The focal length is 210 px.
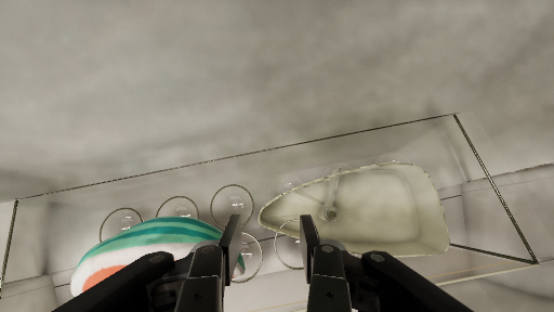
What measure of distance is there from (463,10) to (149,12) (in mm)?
158

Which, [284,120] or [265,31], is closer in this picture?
[265,31]

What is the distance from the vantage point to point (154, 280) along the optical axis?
0.076 metres

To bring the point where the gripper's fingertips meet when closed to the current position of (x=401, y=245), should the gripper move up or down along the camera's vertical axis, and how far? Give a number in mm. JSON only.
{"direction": "down", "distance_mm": 26}

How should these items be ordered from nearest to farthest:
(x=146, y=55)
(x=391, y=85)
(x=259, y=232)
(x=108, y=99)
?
(x=146, y=55)
(x=108, y=99)
(x=391, y=85)
(x=259, y=232)

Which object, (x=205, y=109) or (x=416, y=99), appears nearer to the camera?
(x=205, y=109)

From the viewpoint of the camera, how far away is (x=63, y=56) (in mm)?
92

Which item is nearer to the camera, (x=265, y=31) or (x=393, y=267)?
(x=393, y=267)

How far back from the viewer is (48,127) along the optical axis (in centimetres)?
13.3

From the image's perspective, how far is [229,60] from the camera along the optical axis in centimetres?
11.2

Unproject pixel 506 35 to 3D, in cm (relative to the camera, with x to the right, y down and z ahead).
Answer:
(15.5, -8.1, 13.9)

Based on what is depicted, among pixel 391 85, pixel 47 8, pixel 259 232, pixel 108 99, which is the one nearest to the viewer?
pixel 47 8

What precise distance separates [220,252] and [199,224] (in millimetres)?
82

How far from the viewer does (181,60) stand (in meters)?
0.106

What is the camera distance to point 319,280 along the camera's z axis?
6.5 cm

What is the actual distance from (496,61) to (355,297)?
0.651 ft

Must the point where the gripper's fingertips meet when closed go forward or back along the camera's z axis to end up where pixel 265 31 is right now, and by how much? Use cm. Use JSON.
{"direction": "back", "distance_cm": 3.5}

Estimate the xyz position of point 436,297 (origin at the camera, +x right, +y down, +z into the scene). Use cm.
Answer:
(4.9, 4.3, 6.3)

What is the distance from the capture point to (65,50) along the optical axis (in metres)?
0.089

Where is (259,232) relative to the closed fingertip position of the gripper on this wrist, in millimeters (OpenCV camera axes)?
(-14, 27, 68)

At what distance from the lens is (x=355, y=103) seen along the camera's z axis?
0.189 meters

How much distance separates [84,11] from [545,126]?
26.2 centimetres

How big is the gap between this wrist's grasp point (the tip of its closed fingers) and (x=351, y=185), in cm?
9.6

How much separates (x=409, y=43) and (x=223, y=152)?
177mm

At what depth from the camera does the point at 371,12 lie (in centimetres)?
10.3

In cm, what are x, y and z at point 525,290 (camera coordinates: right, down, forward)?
(17.5, 9.5, 14.6)

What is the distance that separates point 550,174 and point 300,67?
180 mm
